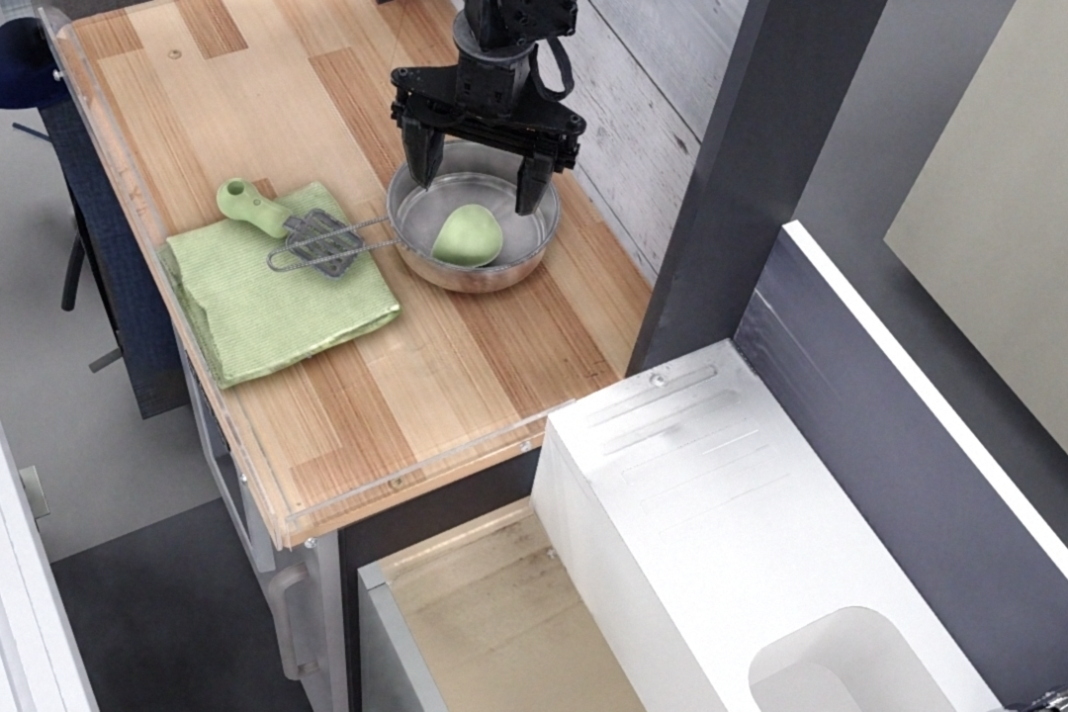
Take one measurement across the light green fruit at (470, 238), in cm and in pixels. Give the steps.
Actual size ≈ 3.4 cm
Edge pixels: (444, 225), (499, 252)
Size in pixels = sqrt((499 - 444)^2 + (252 - 225)^2) = 61 px
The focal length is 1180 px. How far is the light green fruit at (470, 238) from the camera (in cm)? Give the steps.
Depth = focal length * actual size / size in pixels = 1180 * 3.4 / 61 = 65.8 cm
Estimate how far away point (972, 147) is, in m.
1.19
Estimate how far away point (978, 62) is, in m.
1.61
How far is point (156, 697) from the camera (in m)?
1.06
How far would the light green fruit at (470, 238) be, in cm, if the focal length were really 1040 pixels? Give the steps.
Depth = focal length * actual size / size in pixels = 1040 * 3.4 / 61 = 58.0 cm
